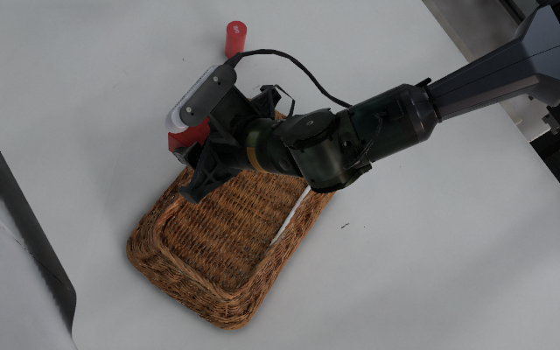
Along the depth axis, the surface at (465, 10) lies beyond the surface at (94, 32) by 424 mm.
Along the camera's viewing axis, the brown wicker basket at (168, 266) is 835 mm out.
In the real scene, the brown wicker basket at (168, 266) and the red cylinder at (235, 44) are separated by 331 mm, point to point.
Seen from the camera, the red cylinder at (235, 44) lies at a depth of 953 mm.
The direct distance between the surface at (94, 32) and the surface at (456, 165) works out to 564 mm.
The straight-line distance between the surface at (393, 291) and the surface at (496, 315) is 145 mm.
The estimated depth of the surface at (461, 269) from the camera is 929 mm.
